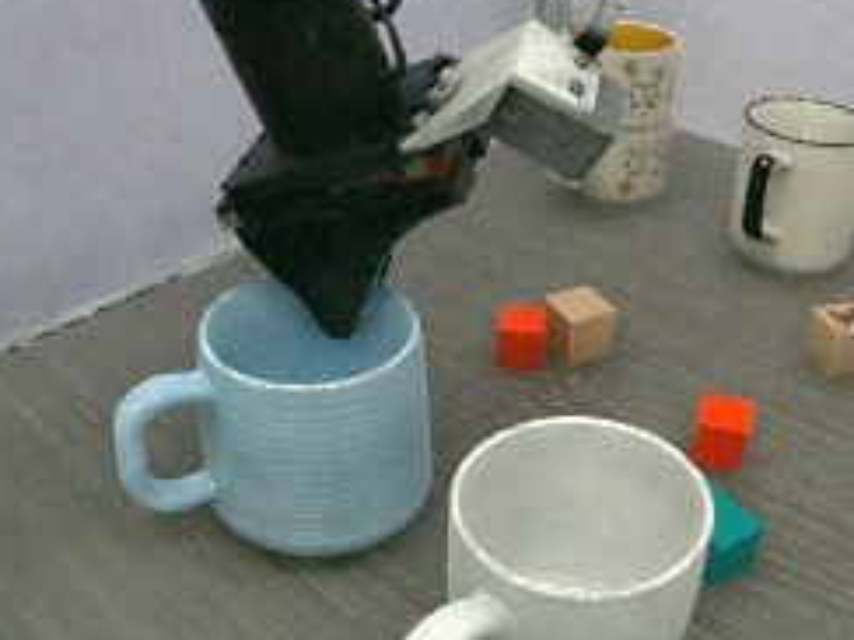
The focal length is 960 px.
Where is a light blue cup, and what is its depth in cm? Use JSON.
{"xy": [313, 477], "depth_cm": 36.2}
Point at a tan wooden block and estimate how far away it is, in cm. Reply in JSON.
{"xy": [586, 316], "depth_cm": 51.5}
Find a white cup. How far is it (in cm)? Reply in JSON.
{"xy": [803, 145], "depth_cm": 57.0}
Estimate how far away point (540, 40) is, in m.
0.336
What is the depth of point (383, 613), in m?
0.367
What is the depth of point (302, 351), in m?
0.445
